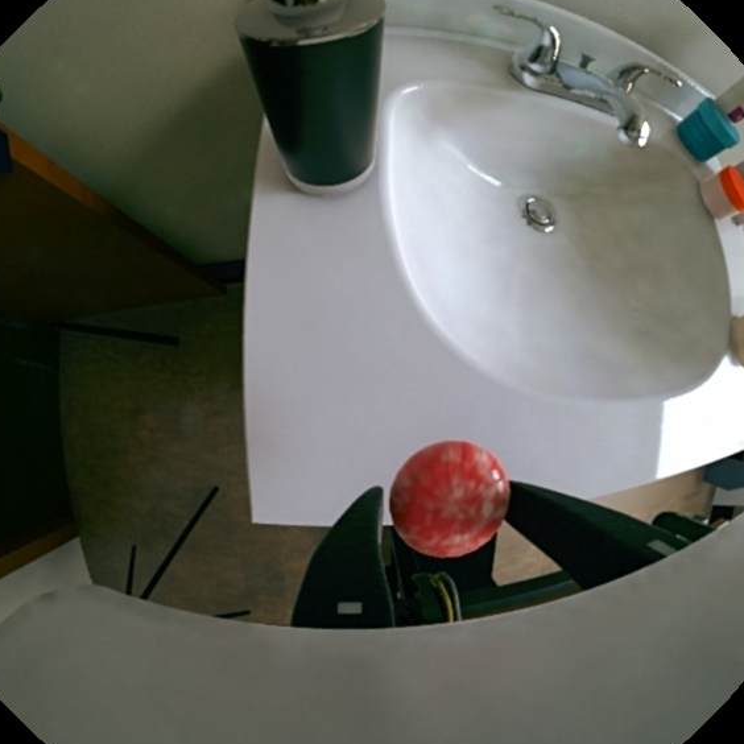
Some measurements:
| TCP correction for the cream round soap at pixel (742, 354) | right: 37.3 cm and up: 7.7 cm |
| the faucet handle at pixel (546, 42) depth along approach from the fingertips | 2.0 cm |
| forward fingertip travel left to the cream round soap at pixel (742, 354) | 5.3 cm |
